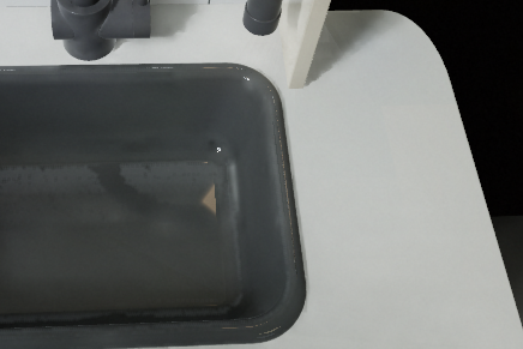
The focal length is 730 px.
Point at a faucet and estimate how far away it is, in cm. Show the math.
Location: (86, 28)
Endpoints: (51, 21), (133, 16)
Apparent span = sqrt((133 - 51)^2 + (21 - 16)^2) = 82 px
True span: about 5.0 cm
Distance = focal length * true span / apparent span = 730 * 5.0 / 82 = 44.5 cm
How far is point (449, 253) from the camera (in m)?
0.421
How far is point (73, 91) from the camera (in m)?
0.477
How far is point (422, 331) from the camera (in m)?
0.396
